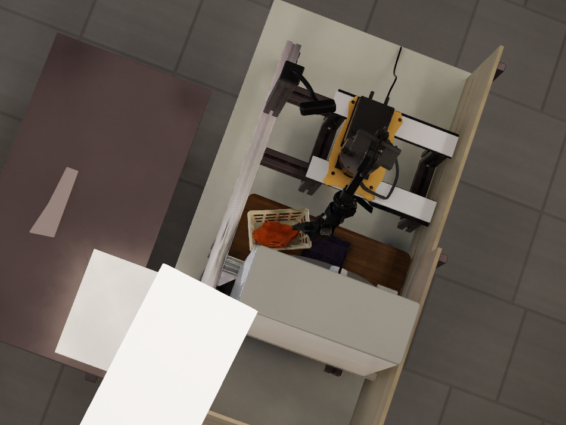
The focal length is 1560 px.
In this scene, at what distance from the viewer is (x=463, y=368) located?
187.35 inches

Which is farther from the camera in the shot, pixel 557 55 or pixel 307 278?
pixel 557 55

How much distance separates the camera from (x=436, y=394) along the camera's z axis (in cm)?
473.4

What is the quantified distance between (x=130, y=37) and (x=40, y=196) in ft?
3.271

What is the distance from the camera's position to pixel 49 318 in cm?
388.8

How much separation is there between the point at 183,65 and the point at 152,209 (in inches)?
37.08

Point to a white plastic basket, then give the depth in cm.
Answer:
(304,211), 379.0 cm

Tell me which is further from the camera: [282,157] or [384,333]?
[282,157]

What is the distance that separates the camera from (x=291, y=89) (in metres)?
3.591

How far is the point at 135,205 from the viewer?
3.962 m

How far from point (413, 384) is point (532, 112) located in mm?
942

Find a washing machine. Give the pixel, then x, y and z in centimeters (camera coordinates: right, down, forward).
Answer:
(348, 312), at (14.1, 21.6, 337.0)

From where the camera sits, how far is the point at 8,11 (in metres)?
4.752

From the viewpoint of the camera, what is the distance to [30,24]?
475.4 cm

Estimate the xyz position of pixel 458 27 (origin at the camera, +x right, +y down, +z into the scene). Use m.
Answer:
(0.554, -0.584, 4.933)

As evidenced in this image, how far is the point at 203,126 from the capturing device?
187.94 inches

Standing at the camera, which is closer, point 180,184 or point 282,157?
point 282,157

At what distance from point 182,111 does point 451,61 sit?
3.985ft

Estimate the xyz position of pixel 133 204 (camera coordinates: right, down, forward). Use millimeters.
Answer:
(-378, -20, 3962)

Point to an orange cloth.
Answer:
[263,237]
